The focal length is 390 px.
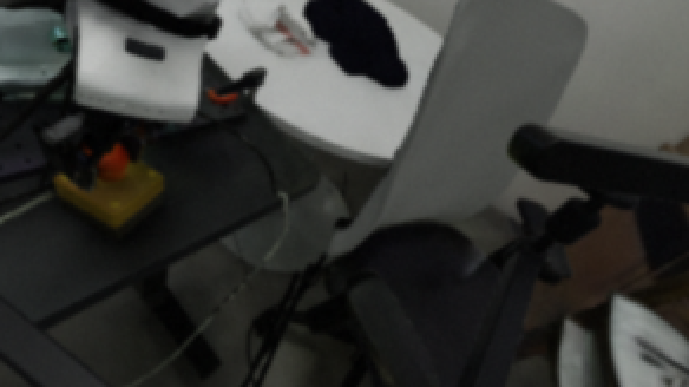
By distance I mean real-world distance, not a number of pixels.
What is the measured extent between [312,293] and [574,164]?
3.991 feet

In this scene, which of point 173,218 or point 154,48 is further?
point 173,218

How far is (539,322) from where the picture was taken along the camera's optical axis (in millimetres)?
1585

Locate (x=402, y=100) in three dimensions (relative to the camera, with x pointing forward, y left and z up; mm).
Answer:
(981, -142, 232)

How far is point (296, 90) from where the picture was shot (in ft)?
2.727

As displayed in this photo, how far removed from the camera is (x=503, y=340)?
0.887 ft

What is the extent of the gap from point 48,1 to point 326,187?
60.73 inches

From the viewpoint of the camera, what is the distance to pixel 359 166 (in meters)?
1.952

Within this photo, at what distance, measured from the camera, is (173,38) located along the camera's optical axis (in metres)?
0.235

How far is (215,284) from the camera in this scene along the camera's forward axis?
1.271m

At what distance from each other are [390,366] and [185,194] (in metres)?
0.418

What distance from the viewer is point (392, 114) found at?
3.016ft

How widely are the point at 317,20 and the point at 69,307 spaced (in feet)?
2.947

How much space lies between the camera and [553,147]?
24.9 centimetres

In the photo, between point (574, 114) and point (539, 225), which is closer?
point (539, 225)

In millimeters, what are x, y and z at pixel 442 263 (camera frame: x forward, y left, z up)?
(1065, -260, -185)

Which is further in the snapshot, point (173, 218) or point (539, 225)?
point (539, 225)

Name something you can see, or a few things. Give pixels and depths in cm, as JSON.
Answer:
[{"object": "white cloth", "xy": [279, 31], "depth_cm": 92.5}, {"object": "office chair", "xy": [430, 324], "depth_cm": 92.1}, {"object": "black cloth garment", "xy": [352, 22], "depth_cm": 103.4}]
